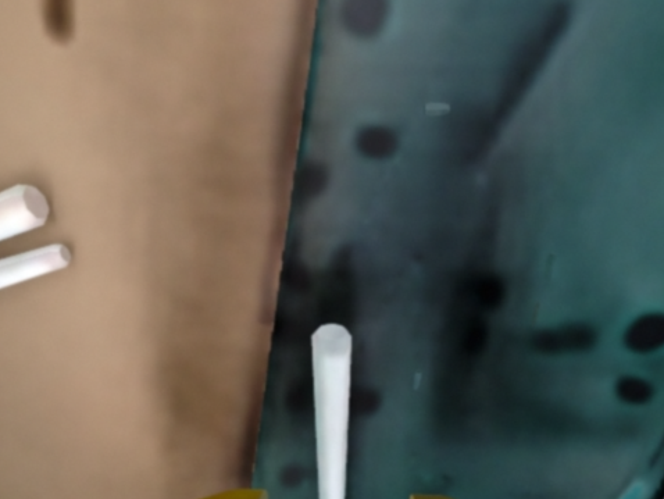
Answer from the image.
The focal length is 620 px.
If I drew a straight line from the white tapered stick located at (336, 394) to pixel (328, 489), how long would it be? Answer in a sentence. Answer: The actual distance between the white tapered stick located at (336, 394) and pixel (328, 489) is close to 2.0 cm.
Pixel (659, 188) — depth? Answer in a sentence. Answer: From the viewpoint of this photo, pixel (659, 188) is 8.5 cm away.
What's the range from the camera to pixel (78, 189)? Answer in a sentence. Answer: Pixel (78, 189) is at a depth of 8.5 cm.
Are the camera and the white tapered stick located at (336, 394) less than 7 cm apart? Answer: No.
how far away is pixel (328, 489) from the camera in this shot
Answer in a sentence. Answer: The camera depth at pixel (328, 489) is 10.2 cm.
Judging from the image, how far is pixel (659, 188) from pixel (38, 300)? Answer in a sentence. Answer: The real-world distance between pixel (659, 188) and pixel (38, 300) is approximately 9.0 cm.
